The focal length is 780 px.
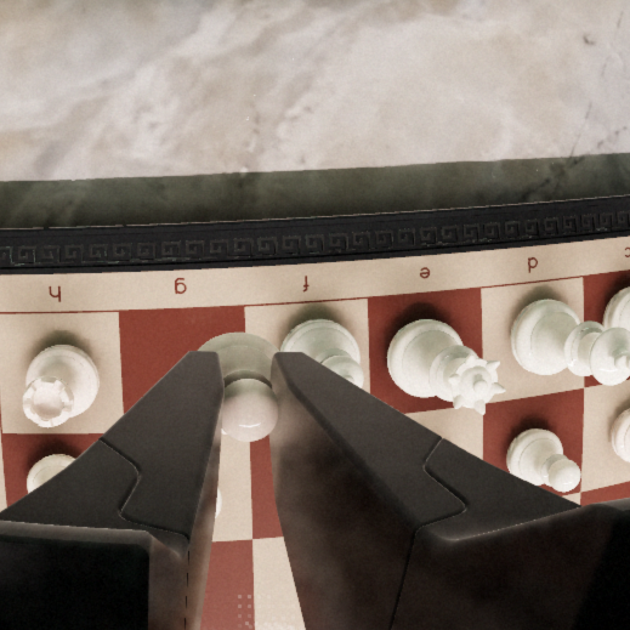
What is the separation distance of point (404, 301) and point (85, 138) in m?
0.094

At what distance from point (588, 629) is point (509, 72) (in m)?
0.200

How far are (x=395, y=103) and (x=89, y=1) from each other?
0.090 m

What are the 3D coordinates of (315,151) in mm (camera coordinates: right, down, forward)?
(0, -44, 208)

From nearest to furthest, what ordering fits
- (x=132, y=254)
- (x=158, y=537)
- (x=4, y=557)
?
(x=4, y=557) → (x=158, y=537) → (x=132, y=254)

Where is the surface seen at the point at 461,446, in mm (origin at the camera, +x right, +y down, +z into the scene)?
(40, 36, 207)

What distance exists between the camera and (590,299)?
21.0 centimetres

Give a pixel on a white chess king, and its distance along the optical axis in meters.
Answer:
(580, 346), 0.179 meters

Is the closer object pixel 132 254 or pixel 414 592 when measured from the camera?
pixel 414 592

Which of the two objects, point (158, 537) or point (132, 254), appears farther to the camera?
point (132, 254)

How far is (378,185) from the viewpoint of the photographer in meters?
0.212

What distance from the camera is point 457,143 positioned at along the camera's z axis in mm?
215

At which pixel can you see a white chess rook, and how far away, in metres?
(55, 372), 0.174 metres

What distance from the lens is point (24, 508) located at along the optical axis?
0.056 m

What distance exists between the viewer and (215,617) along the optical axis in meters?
0.201

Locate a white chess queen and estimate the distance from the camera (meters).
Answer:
(453, 378), 0.163 meters

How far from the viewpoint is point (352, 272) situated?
197mm

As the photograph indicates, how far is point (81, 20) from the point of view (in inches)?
7.57

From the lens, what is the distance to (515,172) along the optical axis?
0.219m
